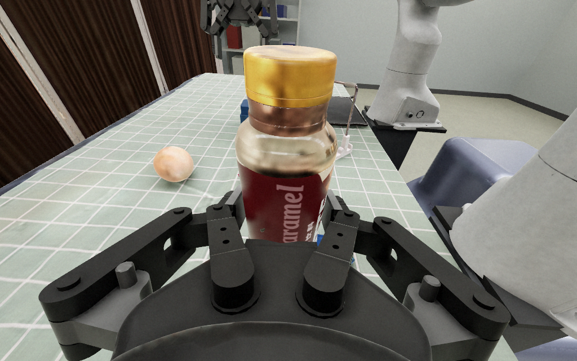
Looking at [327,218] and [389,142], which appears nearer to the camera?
[327,218]

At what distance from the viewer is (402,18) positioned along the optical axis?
51.4 centimetres

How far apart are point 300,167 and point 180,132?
1.686 feet

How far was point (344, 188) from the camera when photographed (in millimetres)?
378

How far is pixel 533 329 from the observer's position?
25.8 cm

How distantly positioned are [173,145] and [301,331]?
520 millimetres

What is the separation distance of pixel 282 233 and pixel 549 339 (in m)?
0.434

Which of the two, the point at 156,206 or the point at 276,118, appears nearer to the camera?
the point at 276,118

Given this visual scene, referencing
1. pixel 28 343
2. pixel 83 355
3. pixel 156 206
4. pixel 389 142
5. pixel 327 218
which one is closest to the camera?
pixel 83 355

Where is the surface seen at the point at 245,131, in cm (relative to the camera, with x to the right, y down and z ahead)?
(-2.0, -2.3, 9.6)

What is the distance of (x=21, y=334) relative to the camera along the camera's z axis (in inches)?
7.42

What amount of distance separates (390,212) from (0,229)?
0.558 m

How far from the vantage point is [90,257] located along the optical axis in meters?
0.248

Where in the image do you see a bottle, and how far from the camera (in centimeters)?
[297,161], 8.8 centimeters

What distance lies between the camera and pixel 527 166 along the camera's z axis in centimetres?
22.6

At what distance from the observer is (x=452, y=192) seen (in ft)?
1.622

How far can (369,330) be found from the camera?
0.053 metres

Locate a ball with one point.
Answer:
[175, 159]

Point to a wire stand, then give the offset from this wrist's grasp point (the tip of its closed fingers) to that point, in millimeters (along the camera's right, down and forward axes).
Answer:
(340, 153), offset (119, -74, 297)

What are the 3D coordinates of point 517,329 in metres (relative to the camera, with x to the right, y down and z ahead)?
(0.294, 0.190, 0.260)
